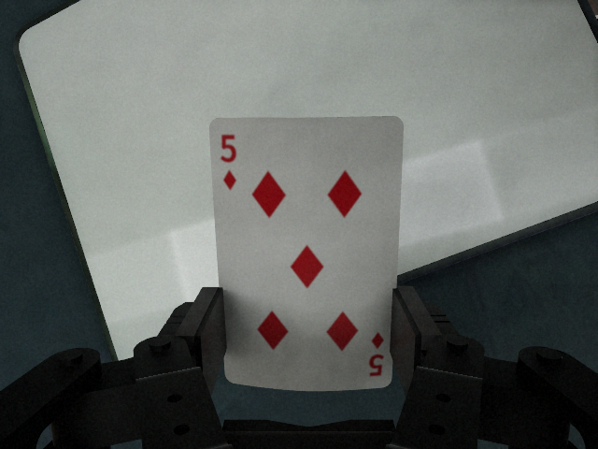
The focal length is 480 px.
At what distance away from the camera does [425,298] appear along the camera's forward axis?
252mm

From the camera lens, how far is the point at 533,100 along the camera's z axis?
0.24 metres

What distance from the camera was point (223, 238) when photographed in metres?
0.15

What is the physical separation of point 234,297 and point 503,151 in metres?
0.16

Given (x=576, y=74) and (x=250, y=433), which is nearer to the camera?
(x=250, y=433)

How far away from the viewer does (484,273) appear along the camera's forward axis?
0.25m

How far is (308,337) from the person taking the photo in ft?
0.50

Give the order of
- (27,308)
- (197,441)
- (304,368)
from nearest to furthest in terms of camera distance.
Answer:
1. (197,441)
2. (304,368)
3. (27,308)

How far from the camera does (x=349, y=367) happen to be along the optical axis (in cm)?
15.6

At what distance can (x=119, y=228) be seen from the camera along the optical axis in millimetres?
285

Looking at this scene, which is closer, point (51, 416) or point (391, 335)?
point (51, 416)

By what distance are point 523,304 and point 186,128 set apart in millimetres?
205

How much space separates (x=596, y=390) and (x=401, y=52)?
0.20 meters

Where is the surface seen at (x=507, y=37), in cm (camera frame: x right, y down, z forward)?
(10.5, -9.4, 24.3)

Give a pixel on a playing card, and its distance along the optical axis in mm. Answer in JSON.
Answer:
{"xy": [301, 175], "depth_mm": 137}

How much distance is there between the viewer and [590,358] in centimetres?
23.4

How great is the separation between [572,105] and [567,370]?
0.18 m

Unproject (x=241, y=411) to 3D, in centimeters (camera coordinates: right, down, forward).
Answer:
(-3.2, 10.4, 27.0)
